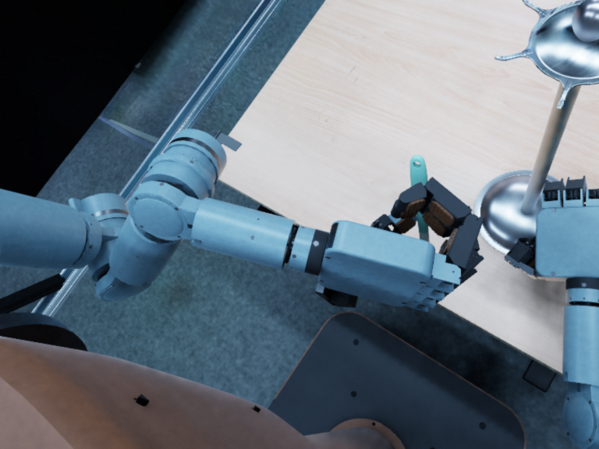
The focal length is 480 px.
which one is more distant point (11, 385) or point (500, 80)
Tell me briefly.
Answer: Point (500, 80) is farther.
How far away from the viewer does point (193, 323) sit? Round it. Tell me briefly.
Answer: I'd say 1.5 meters.
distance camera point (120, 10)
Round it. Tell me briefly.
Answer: Depth: 1.7 meters.
